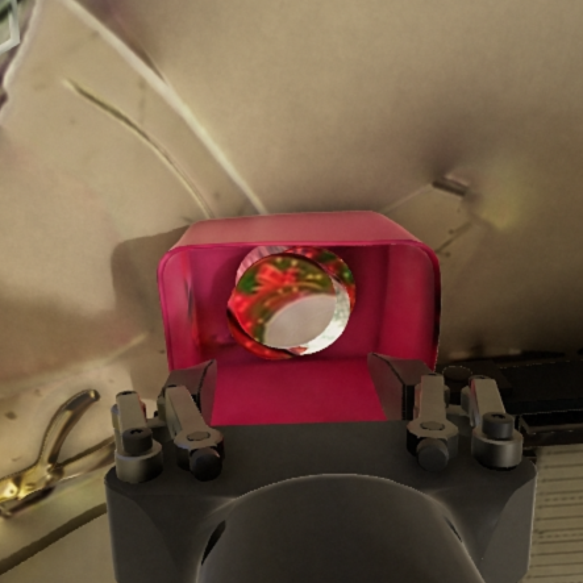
**How far off is pixel [503, 63] from whoever took this picture? A rough figure will do.**
~28 centimeters

**How far off is pixel [287, 73] from whoever took this picture? A rough figure will do.**
~28 centimeters

**How far off is pixel [162, 371] from whoever took this picture? A rough figure will do.**
~34 centimeters

**How far off is pixel [73, 246] from whoever took this picture? A rough figure will do.**
~30 centimeters

**How far off is pixel [365, 259] from whoever took this picture? A rough figure will do.**
~31 centimeters

**How far off is pixel [465, 300] from whoever took this picture? A rough figure will do.**
~33 centimeters

**What's the distance from my viewpoint to pixel [392, 575]? A rough figure will do.**
~7 centimeters

**In three-dimensional space, how far apart are pixel [73, 246] and pixel [503, 63]? A rough figure will do.**
~24 centimeters

